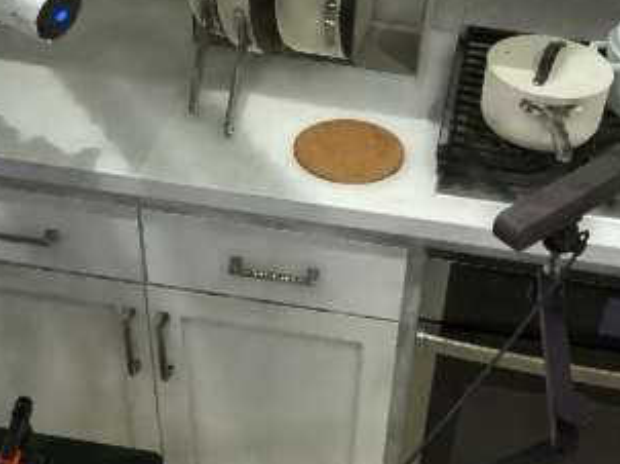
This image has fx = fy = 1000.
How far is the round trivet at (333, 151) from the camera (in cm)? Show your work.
Actual span: about 18.2 cm
Edge pixels: (294, 151), (404, 151)
Apparent span = 404 - 294 = 110 px
Distance from the camera = focal length * actual span / apparent span = 1000 * 18.2 / 110 = 165.5 cm
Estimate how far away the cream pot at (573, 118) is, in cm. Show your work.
Actual span: about 19.4 cm
Edge pixels: (480, 104), (599, 126)
Apparent span = sqrt((599 - 480)^2 + (126 - 104)^2) = 121 px
Distance from the camera = focal length * actual span / apparent span = 1000 * 19.4 / 121 = 160.3 cm
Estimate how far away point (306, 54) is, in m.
1.885
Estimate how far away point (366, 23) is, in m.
1.954
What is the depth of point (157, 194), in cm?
156.7
